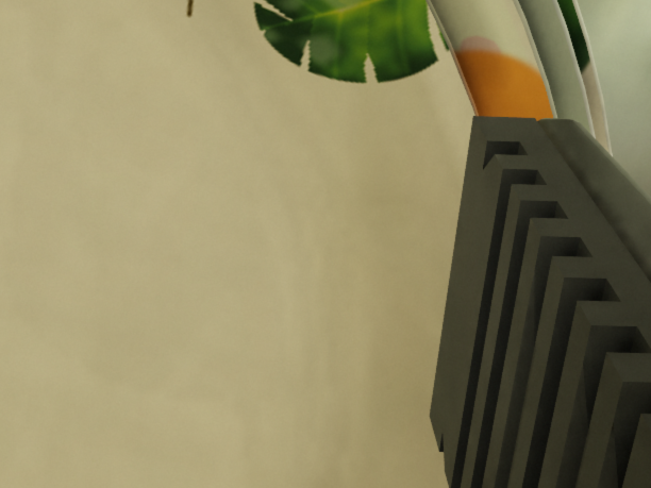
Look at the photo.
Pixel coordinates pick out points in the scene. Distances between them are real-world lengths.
The distance from point (441, 354) to point (348, 325) is 10.0 centimetres.
The distance from point (138, 318) to point (553, 34) is 8.0 centimetres.
The distance from point (264, 440) to point (422, 310) is 4.2 centimetres.
Point (441, 354) is at a depth of 7.5 centimetres.
Relative to the camera, point (422, 310) sits at a depth of 16.7 centimetres.
Along the camera's viewing axis, point (178, 286) is 17.0 centimetres out.
